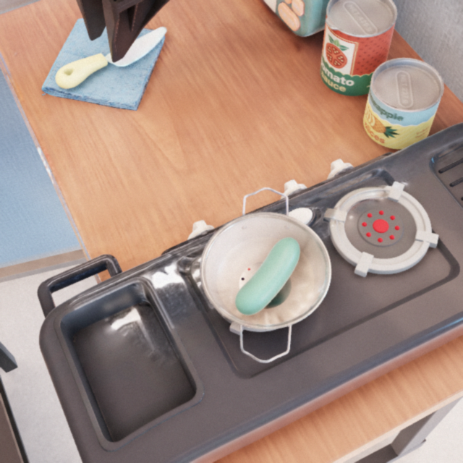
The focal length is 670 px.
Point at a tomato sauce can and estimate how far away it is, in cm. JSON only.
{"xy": [333, 71], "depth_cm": 65.8}
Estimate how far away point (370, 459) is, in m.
1.140
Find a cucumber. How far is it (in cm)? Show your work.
Position in the image: (274, 276)
Endpoints: (241, 313), (297, 242)
Size in pixels = √((297 - 241)² + (313 - 242)²) = 90 px
Real size ≈ 7.0 cm
Depth = focal length · real size / size in pixels = 670 · 7.0 / 90 = 52.1 cm
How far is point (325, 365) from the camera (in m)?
0.489
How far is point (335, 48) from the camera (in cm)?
63.4
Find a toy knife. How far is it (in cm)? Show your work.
Position in the image: (138, 50)
Endpoints: (55, 81), (162, 38)
Size in pixels = √((162 - 55)² + (81 - 38)²) = 115 px
Real size ≈ 12.4 cm
Depth = focal length · real size / size in pixels = 670 · 12.4 / 115 = 72.2 cm
